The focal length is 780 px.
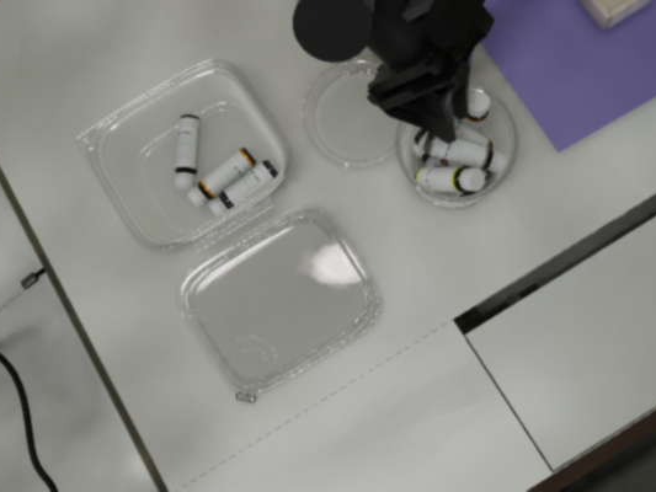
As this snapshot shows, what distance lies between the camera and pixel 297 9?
550mm

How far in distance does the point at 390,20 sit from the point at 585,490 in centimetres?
47.9

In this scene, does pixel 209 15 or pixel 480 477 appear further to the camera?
pixel 209 15

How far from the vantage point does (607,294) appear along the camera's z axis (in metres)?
0.768

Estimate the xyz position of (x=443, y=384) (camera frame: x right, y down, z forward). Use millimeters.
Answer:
(114, 136, 770)

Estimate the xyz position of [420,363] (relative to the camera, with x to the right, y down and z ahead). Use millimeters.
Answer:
(92, 117, 777)

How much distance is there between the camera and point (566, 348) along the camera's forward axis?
2.502 feet

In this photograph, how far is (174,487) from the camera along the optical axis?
2.566ft

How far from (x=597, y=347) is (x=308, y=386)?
286mm

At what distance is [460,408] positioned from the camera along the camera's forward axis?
0.764 metres

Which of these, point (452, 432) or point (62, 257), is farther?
point (62, 257)

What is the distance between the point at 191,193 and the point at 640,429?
3.295 ft

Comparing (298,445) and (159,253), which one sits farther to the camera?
(159,253)

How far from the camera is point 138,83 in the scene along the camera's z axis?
2.877 ft

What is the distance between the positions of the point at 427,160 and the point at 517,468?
31.3cm

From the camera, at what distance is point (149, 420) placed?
0.799m

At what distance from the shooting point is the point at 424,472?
75.6 cm

